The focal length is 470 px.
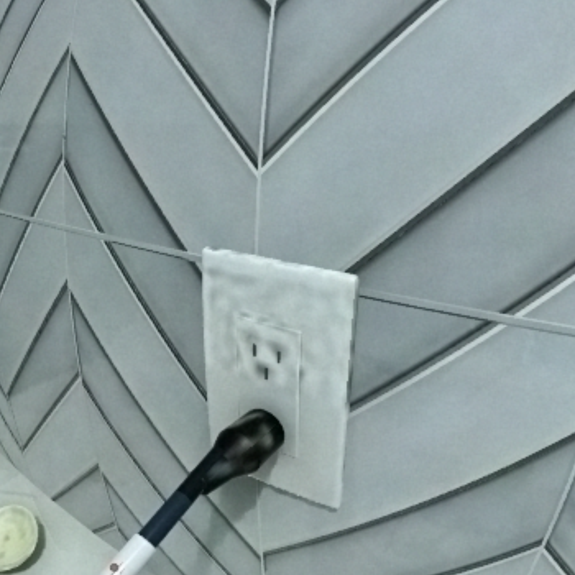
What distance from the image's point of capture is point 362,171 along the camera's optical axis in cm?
16.8

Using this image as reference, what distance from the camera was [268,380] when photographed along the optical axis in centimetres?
20.8

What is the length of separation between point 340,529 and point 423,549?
0.044m

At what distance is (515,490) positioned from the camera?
0.553 ft

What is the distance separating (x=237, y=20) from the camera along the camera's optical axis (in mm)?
179

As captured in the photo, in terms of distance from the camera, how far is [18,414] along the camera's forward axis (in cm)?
39.7

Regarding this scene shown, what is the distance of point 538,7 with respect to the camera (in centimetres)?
12.0

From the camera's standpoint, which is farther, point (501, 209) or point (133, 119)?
point (133, 119)

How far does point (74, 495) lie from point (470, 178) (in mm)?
421

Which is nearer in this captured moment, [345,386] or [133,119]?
[345,386]

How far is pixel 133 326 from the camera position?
258 millimetres

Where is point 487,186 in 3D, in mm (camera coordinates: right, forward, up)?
(68, 146, 34)

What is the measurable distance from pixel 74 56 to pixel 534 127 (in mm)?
252

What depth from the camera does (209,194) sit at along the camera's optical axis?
0.207m

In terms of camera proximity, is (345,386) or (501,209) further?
(345,386)

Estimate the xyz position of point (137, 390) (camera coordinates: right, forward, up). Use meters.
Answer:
(-0.093, 0.273, -0.063)

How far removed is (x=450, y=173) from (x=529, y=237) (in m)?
0.036
